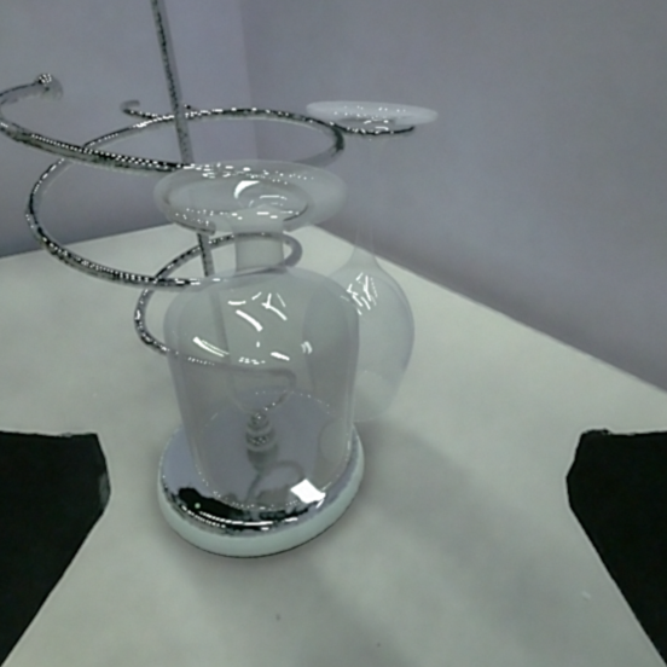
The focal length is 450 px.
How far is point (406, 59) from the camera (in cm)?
54.2
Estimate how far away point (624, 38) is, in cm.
36.4
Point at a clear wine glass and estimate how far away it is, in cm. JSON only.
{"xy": [278, 425], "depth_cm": 14.4}
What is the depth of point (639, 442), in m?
0.063
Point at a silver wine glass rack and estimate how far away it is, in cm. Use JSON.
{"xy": [46, 88], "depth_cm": 21.2}
